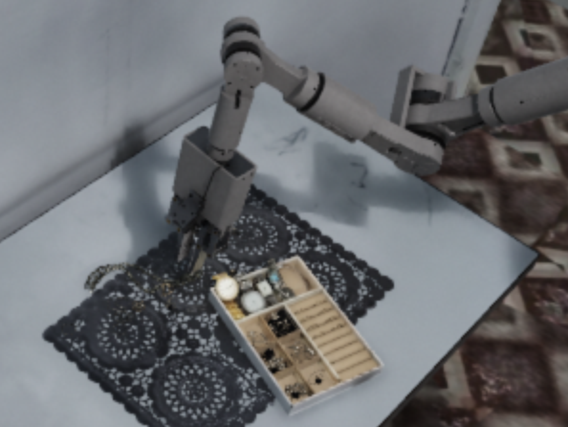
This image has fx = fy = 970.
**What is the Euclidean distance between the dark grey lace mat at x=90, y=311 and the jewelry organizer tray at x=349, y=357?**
Estimated: 0.4 meters.

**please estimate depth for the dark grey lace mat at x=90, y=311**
Depth: 1.4 meters.

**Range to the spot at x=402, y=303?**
About 1.5 meters from the camera.

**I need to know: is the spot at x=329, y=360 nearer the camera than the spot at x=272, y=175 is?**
yep

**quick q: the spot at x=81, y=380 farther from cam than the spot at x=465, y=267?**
nope

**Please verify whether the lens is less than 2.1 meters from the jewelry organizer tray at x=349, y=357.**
yep

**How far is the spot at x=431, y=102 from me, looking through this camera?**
Depth: 1.3 meters.

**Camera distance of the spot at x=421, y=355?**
The camera is 1.4 meters from the spot at x=421, y=355.

